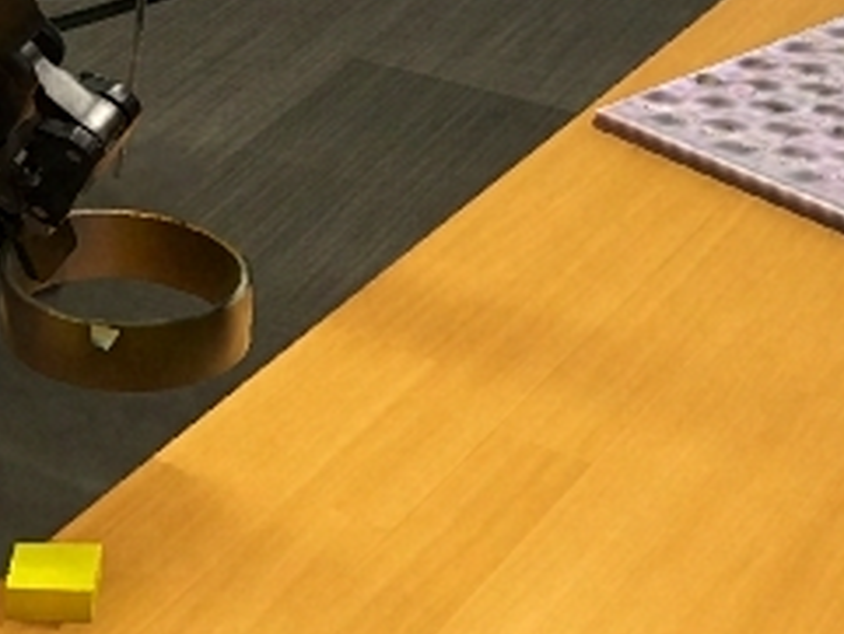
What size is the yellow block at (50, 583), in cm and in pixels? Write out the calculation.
Real span ~ 3.0 cm
Edges: (7, 583), (98, 583)
Span in pixels = 98 - 7 = 91 px
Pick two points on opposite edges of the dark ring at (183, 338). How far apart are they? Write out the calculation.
Real span ~ 8.3 cm
Edges: (0, 299), (252, 299)
Span in pixels = 252 - 0 = 252 px
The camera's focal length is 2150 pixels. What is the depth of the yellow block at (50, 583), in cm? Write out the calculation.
Distance from the camera = focal length * real span / span in pixels = 2150 * 3.0 / 91 = 70.9 cm
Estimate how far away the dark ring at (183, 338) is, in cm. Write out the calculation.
Distance from the camera = focal length * real span / span in pixels = 2150 * 8.3 / 252 = 70.8 cm
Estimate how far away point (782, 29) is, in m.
1.198
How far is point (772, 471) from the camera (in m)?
0.823
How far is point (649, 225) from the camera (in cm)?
99.1
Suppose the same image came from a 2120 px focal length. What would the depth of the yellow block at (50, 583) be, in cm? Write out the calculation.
Distance from the camera = focal length * real span / span in pixels = 2120 * 3.0 / 91 = 69.9 cm
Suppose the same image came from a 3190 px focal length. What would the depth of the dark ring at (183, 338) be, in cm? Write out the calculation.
Distance from the camera = focal length * real span / span in pixels = 3190 * 8.3 / 252 = 105.1 cm
